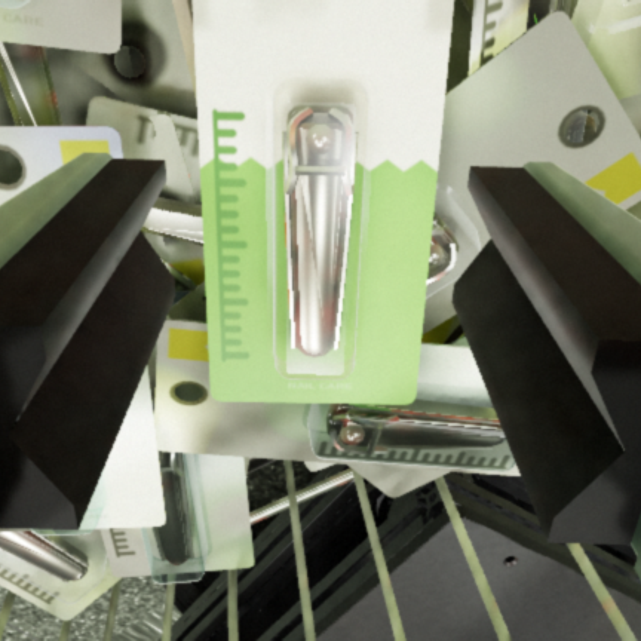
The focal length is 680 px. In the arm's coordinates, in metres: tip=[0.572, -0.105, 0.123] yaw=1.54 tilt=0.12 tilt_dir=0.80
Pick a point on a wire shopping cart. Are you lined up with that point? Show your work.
Wire shopping cart: pixel (336, 480)
Where the gripper would land: (297, 144)
Error right in the picture ≈ 0.023 m
Error up in the picture ≈ -0.158 m
Picture right, in the arm's axes = (cos(yaw), sin(yaw)) = (cos(1.54), sin(1.54)) = (0.031, 1.000)
Picture up, in the arm's axes = (-sin(yaw), cos(yaw)) = (-1.000, 0.031)
Move = error right × picture right + error up × picture up = 0.023 × (0.031, 1.000) + (-0.158) × (-1.000, 0.031) = (0.159, 0.018) m
New position = tip + move = (0.572, -0.105) + (0.159, 0.018) = (0.731, -0.087) m
Length of the move = √(0.159² + 0.018²) = 0.160 m
Lined up (within 0.02 m)? 0.160 ≥ 0.02, so no
